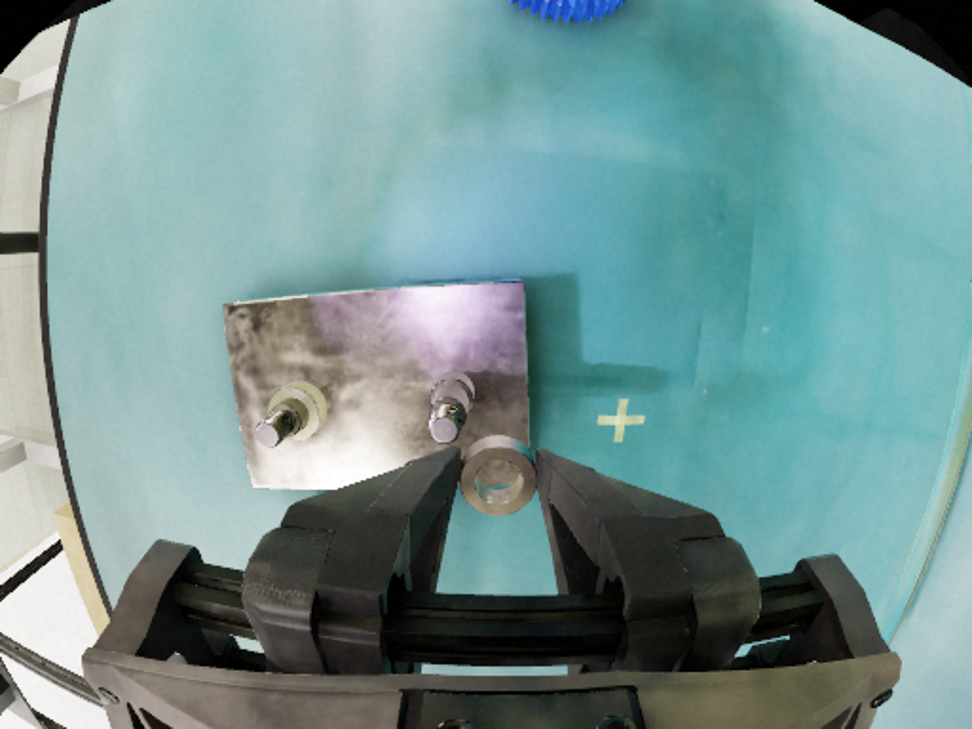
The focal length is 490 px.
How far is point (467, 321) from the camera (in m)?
0.22
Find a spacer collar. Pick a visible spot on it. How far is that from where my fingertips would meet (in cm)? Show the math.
Where the fingertips would meet: pixel (497, 468), depth ≈ 16.1 cm
Spacer collar: pixel (496, 447), depth ≈ 15.0 cm
Ahead = object depth - fingertip depth = 15.0 - 16.1 = -1.1 cm
Right of the fingertips ≈ -0.1 cm
Down from the fingertips ≈ -0.9 cm
Distance = √(ahead² + right² + down²) = √((-1.1)² + (-0.1)² + (-0.9)²) = 1.4 cm
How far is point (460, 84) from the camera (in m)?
0.22
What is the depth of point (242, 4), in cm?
20.6
